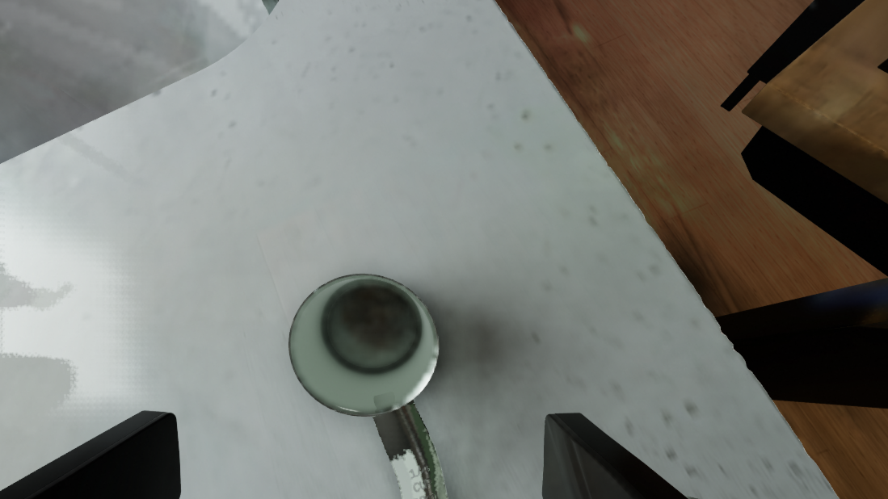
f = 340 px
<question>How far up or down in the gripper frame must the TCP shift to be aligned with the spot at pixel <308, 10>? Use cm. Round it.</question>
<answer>Up 22cm</answer>
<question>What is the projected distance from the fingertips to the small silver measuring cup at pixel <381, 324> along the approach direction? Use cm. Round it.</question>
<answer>Around 7cm</answer>
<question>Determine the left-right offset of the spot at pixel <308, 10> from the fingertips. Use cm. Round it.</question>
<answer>Left 6cm</answer>
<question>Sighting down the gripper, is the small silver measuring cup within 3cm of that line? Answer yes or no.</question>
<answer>Yes</answer>
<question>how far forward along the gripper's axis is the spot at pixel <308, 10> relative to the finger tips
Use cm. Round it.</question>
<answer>Around 16cm</answer>
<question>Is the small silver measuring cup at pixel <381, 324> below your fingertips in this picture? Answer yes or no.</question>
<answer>No</answer>
